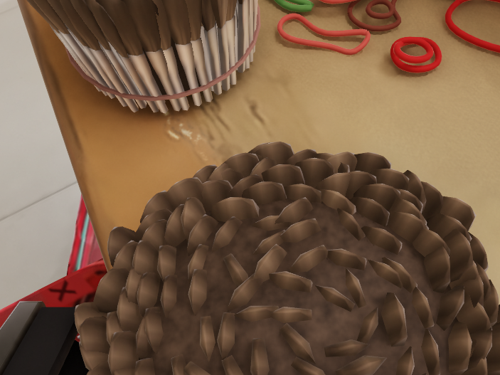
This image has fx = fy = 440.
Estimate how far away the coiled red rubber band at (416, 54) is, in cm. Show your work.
True span ≈ 1.8 cm
Endpoints: (390, 53), (442, 56)
Apparent span = √((442 − 390)² + (56 − 53)²) = 52 px
Depth = focal length × true span ÷ apparent span = 440 × 1.8 ÷ 52 = 15.2 cm
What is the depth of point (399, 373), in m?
0.071
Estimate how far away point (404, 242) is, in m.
0.082
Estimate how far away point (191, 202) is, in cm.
8.1
